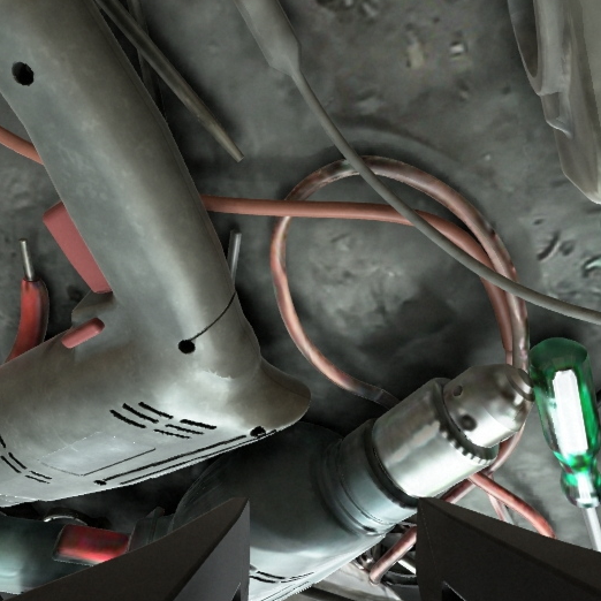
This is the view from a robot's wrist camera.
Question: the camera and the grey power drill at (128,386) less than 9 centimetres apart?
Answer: Nope.

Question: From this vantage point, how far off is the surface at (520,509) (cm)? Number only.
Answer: 24.1

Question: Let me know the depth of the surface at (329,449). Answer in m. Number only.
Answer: 0.235

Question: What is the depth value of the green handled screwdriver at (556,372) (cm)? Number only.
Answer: 19.0

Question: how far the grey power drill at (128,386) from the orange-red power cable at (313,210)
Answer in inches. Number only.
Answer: 3.8

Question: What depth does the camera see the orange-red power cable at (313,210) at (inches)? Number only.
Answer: 7.6

